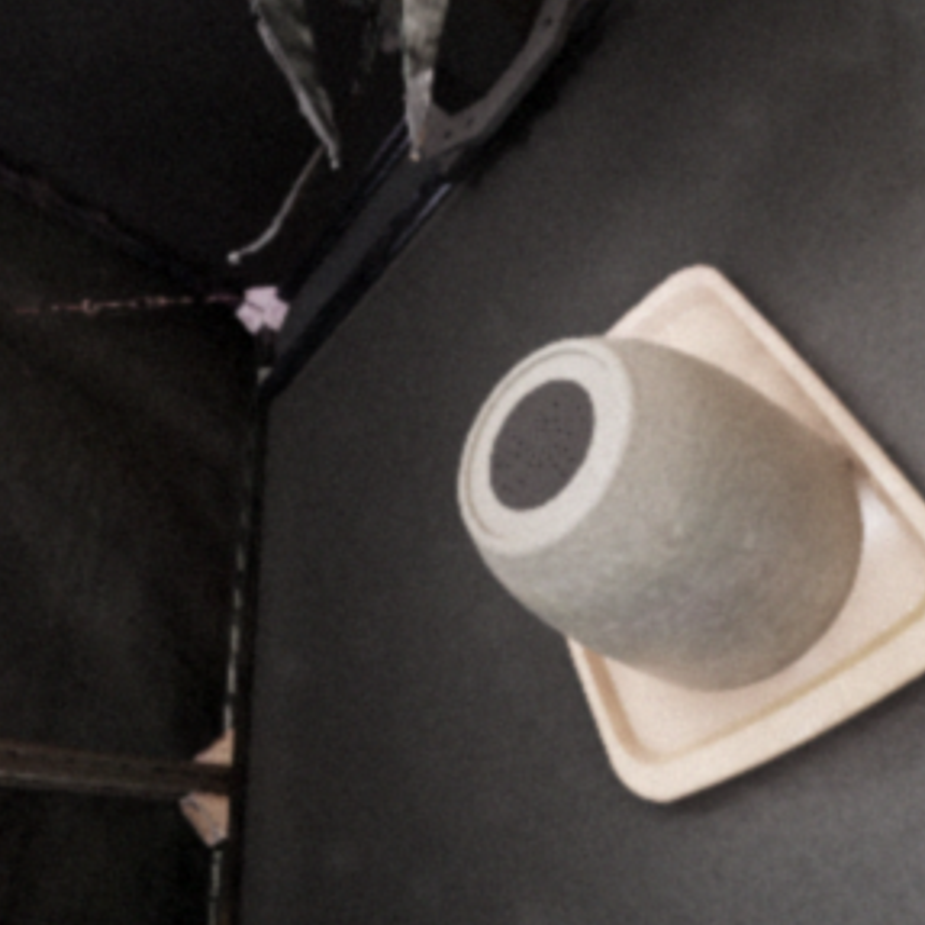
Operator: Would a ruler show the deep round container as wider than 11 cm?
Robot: Yes.
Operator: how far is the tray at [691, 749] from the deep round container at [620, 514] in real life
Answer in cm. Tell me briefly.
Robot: Roughly 11.6 cm in a straight line.
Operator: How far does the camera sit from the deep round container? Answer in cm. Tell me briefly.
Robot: I'd say 20.3 cm.
